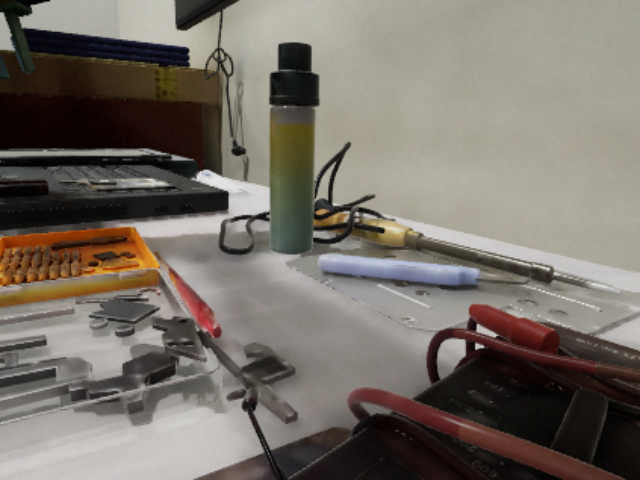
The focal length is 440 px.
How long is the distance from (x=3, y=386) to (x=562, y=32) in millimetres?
496

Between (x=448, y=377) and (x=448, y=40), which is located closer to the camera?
(x=448, y=377)

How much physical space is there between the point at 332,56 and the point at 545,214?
0.435 metres

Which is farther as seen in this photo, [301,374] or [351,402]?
[301,374]

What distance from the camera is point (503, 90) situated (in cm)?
47.6

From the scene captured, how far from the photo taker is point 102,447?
126 millimetres

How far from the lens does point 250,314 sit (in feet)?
0.715

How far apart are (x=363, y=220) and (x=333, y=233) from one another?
0.042 m

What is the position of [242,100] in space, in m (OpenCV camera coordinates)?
(-0.179, -0.323, 1.019)

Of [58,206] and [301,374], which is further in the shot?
[58,206]

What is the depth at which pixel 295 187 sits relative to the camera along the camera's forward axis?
308 mm

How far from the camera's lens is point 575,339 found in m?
0.141

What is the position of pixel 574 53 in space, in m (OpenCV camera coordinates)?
(0.238, -0.174, 0.412)

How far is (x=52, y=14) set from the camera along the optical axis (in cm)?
187.5

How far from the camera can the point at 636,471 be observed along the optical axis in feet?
0.277

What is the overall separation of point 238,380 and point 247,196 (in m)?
0.462

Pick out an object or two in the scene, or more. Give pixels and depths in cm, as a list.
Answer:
- soldering iron (456, 250): 29.9 cm
- yellow green bottle (283, 223): 31.4 cm

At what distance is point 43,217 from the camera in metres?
0.382
